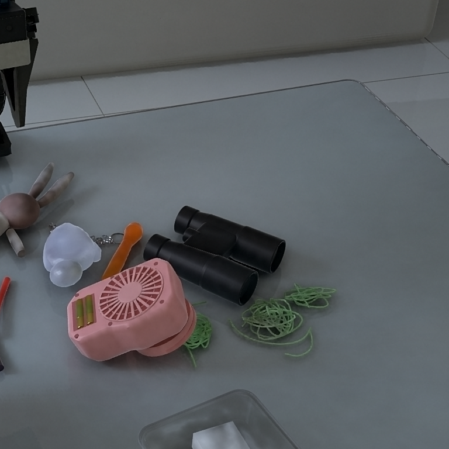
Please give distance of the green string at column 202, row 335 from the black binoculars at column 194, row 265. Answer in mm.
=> 89
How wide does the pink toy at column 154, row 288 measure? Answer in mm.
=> 113
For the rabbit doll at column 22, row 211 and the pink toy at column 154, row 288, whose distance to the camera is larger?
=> rabbit doll
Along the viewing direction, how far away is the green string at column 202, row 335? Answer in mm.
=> 1028
